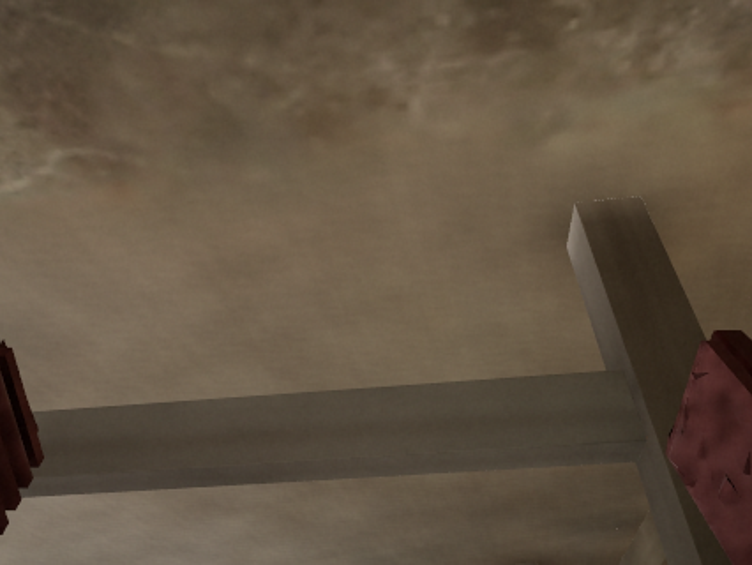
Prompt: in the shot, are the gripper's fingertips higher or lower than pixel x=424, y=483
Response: Higher

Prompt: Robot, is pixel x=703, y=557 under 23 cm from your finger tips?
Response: No

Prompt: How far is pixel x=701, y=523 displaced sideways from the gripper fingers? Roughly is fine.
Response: Right 22 cm

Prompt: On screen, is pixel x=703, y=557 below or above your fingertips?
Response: Below

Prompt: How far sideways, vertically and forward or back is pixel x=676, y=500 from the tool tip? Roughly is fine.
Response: Right 22 cm, then down 27 cm, then forward 23 cm

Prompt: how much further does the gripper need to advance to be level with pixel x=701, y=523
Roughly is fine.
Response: 21 cm

